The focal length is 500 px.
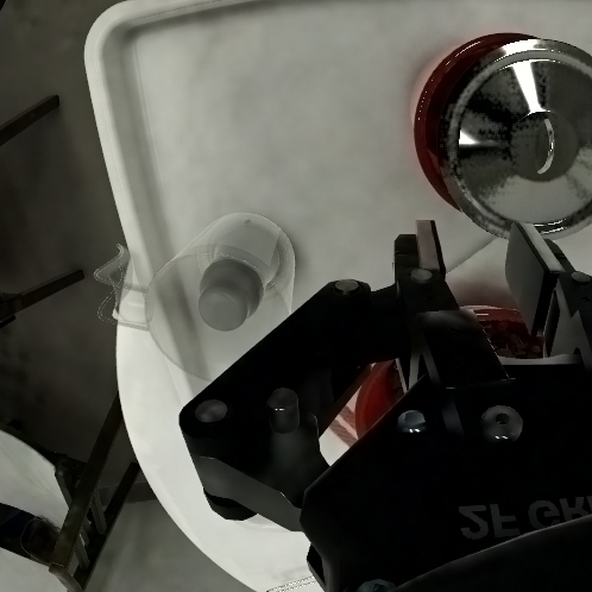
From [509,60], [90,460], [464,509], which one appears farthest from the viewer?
[90,460]

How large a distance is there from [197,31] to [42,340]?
1343 millimetres

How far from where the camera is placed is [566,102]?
0.19 meters

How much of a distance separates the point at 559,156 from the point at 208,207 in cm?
21.6

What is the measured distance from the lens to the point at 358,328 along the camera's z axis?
0.12m

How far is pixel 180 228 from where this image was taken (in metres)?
0.33

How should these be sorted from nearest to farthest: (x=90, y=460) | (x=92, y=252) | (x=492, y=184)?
(x=492, y=184) < (x=90, y=460) < (x=92, y=252)

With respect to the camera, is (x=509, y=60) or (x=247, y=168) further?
(x=247, y=168)

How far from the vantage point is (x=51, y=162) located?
1098mm

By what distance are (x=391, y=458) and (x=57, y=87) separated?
1.21 m

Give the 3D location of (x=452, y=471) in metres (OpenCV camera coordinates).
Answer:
(0.023, 0.027, 0.071)

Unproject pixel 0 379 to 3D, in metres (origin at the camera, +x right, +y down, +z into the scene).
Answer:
(-1.015, 0.285, 1.492)

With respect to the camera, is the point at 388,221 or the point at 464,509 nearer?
the point at 464,509

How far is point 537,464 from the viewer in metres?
0.07

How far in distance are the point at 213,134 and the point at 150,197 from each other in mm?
60

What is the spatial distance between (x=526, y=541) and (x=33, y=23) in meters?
1.28

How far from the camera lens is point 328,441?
0.39 meters

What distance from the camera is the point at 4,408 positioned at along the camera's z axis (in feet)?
5.12

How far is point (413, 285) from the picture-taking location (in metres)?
0.12

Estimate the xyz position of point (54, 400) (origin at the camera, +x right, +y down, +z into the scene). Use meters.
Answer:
(-0.800, 0.338, 1.492)

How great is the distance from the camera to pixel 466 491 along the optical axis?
0.220 ft

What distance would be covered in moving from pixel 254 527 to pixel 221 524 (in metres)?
0.08

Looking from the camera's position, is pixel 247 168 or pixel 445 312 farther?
pixel 247 168
